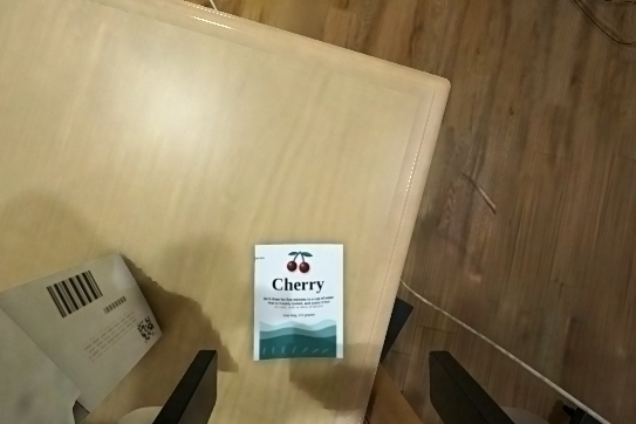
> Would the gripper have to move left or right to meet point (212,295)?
left
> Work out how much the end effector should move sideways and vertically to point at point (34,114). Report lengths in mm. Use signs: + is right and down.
(-208, -133)
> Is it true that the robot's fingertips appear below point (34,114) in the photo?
yes
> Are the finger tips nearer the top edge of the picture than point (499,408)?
yes
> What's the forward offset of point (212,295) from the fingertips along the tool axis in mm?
76
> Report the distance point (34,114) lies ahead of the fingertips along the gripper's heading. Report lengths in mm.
69
